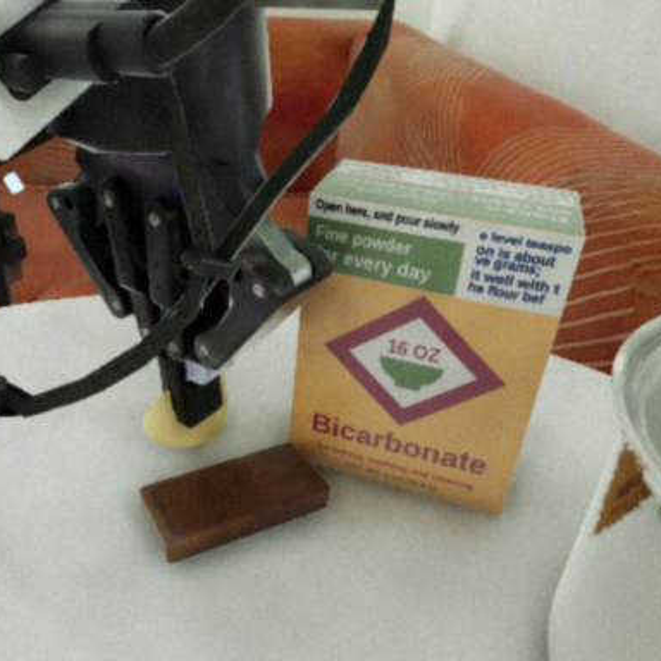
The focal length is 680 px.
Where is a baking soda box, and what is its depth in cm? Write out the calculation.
Position in the image: (455, 408)
Opposite edges: (373, 480), (459, 175)
Size in pixels = sqrt((459 - 373)**2 + (480 - 175)**2) = 317 px
Physical size ~ 12.6 cm
Distance = focal length * physical size / size in pixels = 680 * 12.6 / 317 = 27.0 cm
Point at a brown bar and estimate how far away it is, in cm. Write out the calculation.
Position in the image: (260, 503)
Opposite edges: (149, 527), (316, 471)
Size in pixels = sqrt((316 - 149)**2 + (527 - 471)**2) = 176 px
Physical size ~ 6.9 cm
Distance = focal length * physical size / size in pixels = 680 * 6.9 / 176 = 26.7 cm
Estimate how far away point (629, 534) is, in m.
0.165
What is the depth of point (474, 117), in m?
0.695
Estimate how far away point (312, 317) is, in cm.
25.9
